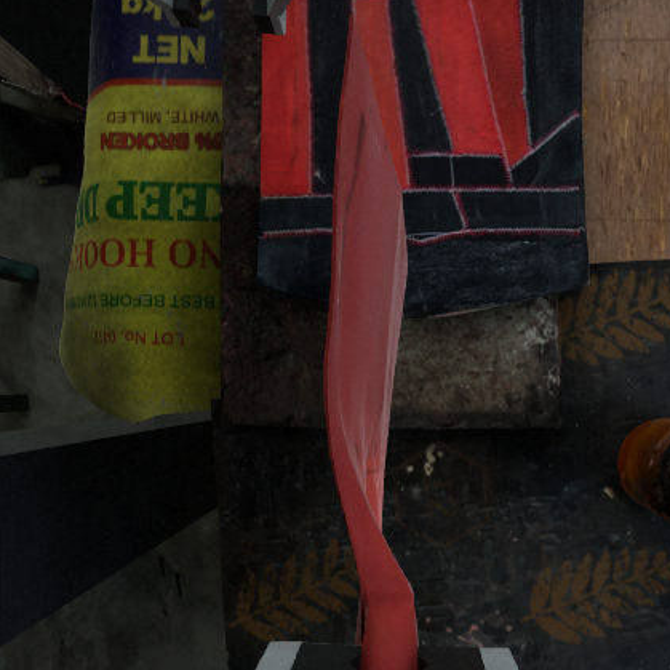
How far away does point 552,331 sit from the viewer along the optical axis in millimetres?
324

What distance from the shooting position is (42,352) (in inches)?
48.00

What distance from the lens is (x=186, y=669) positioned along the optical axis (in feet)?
3.621

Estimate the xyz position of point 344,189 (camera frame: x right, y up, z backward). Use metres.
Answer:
(0.003, 0.028, -0.106)

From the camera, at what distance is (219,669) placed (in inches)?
43.04

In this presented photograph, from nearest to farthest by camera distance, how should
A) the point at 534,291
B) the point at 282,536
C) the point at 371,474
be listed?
the point at 371,474
the point at 534,291
the point at 282,536

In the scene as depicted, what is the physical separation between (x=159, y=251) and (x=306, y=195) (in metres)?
0.124

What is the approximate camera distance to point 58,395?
47.43 inches

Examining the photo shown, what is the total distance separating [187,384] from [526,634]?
296mm

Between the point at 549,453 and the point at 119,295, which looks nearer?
the point at 549,453

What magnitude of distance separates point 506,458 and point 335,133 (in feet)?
0.790

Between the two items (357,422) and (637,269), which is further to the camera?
(637,269)

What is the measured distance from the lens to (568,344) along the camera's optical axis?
33.4 centimetres

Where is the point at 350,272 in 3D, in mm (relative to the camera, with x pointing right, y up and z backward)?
(4, 13, -115)

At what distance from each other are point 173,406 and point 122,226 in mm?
136

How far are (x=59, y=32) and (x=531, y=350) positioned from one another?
1.969 feet

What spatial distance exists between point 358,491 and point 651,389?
1.024 feet

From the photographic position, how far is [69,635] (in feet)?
3.764

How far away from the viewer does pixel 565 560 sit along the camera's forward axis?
31.9cm

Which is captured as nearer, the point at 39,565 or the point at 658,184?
the point at 658,184

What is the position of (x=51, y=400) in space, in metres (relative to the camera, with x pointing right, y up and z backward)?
(-0.613, -0.154, -1.206)

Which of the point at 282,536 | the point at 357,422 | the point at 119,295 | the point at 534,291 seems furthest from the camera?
the point at 119,295

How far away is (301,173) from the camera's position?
351 mm
